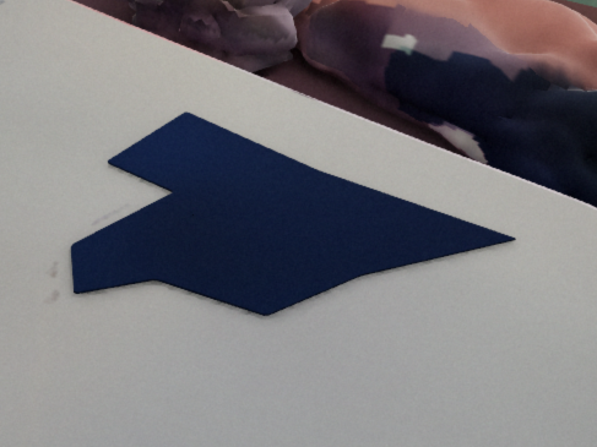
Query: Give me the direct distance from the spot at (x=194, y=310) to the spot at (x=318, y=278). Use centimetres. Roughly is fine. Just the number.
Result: 7
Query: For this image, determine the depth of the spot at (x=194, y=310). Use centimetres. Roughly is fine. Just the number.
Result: 39
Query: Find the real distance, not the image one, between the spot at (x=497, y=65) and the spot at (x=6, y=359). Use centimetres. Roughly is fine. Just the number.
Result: 68
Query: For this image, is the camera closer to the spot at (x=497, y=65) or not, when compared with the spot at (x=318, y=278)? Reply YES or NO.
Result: NO
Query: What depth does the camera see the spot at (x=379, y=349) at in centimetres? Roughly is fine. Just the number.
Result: 39
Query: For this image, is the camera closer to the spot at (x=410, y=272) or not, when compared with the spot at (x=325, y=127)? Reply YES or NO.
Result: YES
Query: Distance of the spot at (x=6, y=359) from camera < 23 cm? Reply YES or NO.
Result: NO
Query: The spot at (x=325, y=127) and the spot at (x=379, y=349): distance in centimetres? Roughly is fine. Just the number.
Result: 22
